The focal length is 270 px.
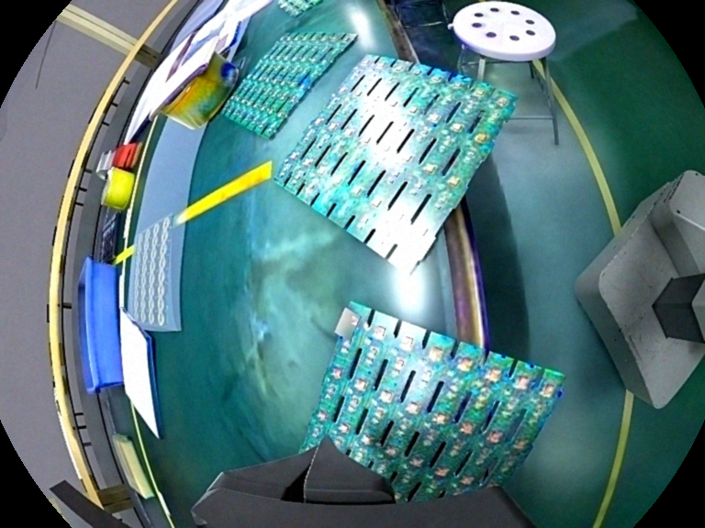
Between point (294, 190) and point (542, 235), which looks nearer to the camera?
point (294, 190)

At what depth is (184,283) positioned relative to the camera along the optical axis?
245mm

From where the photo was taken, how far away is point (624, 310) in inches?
16.29

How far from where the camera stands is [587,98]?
2.141ft

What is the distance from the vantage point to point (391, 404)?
0.445 ft

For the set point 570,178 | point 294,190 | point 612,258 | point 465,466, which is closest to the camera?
point 465,466

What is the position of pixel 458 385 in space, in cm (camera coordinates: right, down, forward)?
(5.5, 6.4, 12.1)

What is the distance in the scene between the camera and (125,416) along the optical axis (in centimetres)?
34.3

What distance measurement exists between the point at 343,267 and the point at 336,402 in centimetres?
8.6

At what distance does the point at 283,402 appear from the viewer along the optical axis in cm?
17.1

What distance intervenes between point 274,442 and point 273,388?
0.049m

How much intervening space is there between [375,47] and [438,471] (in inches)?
12.66

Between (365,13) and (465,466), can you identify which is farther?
(365,13)

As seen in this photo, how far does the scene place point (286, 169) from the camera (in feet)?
0.630

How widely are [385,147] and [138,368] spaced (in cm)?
42.1

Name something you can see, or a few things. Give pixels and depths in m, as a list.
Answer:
- circuit board panel (462, 371): 0.122 m

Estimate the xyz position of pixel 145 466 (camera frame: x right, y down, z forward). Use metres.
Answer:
(-0.412, 0.403, 0.301)

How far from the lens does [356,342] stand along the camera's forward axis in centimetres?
15.0
